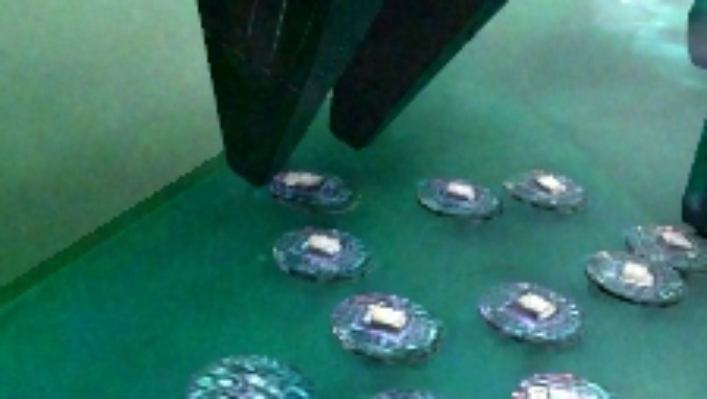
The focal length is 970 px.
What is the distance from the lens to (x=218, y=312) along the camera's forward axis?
0.595 feet

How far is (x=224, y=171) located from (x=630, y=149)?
0.122m

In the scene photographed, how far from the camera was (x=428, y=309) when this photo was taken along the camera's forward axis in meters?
0.192

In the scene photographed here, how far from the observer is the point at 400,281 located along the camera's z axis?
0.200 m

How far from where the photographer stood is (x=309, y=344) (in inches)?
6.92

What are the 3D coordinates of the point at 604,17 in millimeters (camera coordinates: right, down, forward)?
(110, -80, 434)

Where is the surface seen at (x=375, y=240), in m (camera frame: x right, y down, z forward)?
(0.005, 0.009, 0.215)

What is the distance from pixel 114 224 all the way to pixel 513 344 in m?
0.087

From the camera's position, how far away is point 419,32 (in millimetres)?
220

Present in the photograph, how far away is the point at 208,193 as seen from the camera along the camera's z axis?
0.227 metres

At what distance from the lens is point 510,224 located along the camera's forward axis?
0.231m

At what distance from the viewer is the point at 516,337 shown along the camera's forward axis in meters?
0.182
